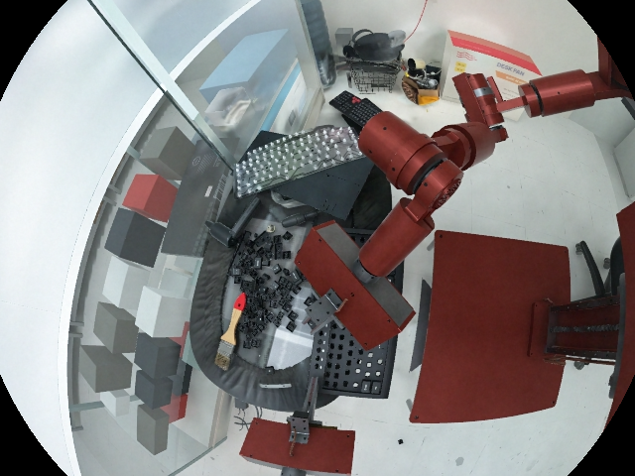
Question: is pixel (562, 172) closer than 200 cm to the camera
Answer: yes

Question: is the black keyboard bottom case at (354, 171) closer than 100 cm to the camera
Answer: yes

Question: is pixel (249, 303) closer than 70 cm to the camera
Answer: yes

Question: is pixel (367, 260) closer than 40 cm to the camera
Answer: yes

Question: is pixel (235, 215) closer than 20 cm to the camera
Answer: no

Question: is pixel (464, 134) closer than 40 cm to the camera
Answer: yes

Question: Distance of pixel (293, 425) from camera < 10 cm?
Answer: no

